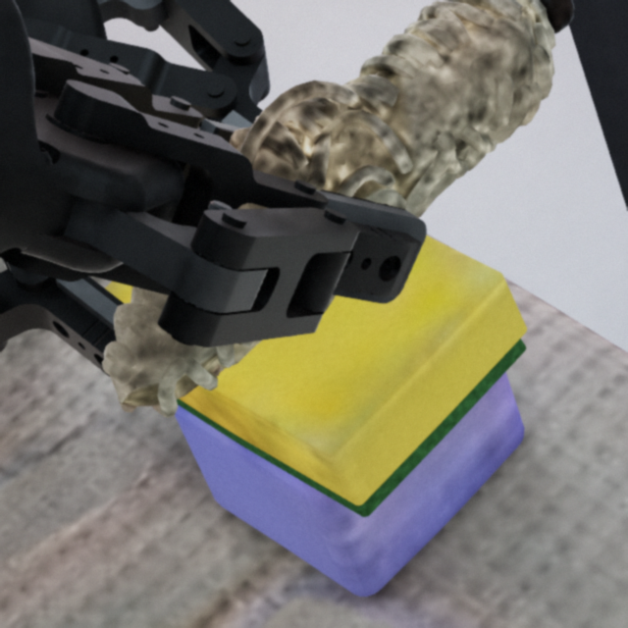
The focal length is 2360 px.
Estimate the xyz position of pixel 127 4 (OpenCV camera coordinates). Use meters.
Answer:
(-0.055, -0.091, 0.696)

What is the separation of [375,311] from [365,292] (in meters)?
0.08

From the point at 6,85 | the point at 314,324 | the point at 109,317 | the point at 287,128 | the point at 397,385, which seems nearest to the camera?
the point at 6,85

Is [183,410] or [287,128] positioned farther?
[183,410]

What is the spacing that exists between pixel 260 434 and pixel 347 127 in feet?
0.35

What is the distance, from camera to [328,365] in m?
0.61

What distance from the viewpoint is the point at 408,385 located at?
23.54 inches

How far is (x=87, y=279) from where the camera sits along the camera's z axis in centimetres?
64.2

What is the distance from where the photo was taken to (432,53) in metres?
0.55

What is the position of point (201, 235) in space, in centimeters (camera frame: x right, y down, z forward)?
(-2.2, -1.5, 45.5)

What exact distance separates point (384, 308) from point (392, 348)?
1.5cm

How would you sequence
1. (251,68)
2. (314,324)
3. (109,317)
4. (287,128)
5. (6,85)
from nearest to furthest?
(6,85), (314,324), (287,128), (109,317), (251,68)

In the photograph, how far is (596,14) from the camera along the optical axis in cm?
84.3

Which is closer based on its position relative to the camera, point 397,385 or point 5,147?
point 5,147

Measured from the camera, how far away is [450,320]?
1.982 ft

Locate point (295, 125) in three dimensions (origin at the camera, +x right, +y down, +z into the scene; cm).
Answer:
(-0.4, -4.3, 54.1)

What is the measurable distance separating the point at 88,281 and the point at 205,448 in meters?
0.06

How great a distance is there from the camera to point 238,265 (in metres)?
0.46

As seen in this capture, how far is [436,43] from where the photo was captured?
1.806 feet

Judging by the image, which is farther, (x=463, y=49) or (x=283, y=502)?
(x=283, y=502)

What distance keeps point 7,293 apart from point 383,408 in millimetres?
118

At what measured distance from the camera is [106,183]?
1.513ft

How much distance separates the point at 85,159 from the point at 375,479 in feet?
0.55
